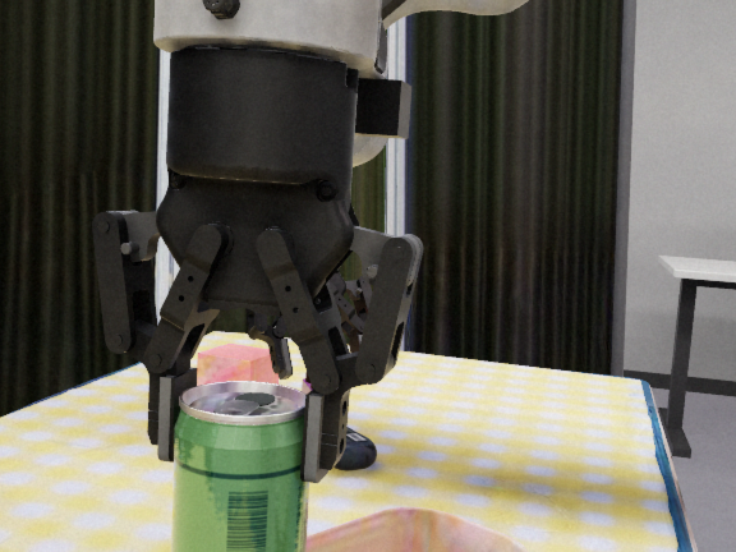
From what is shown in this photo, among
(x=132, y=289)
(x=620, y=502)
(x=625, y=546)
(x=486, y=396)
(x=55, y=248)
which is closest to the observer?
(x=132, y=289)

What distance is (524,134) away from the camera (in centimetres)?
179.0

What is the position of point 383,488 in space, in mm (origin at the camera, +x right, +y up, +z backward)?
(15, -193, -782)

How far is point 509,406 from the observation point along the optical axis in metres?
1.092

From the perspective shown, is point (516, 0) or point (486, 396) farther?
point (486, 396)

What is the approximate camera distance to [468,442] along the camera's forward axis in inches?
36.73

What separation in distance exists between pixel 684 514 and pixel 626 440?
0.686 ft

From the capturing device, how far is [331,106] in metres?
0.327

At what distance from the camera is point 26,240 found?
1321mm

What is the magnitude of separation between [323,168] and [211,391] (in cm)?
11.8

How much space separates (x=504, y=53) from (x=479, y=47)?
0.053 m

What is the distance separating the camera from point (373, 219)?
5.720 ft

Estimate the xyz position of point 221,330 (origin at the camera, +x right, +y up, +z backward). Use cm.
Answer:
(-26.8, -10.0, -159.3)

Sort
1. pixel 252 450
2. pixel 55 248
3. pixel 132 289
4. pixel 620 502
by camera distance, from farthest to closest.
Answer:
pixel 55 248
pixel 620 502
pixel 132 289
pixel 252 450

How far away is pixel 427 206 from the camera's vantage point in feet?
5.804

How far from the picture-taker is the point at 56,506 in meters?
0.703

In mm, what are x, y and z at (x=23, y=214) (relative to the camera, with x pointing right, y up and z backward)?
(-518, 93, -1314)

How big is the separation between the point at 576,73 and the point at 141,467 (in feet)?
4.355

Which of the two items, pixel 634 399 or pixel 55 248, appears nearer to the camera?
pixel 634 399

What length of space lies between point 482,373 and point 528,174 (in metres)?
0.660

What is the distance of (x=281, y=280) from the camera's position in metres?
0.339

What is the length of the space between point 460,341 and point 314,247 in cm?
150.0

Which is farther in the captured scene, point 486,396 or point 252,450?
point 486,396
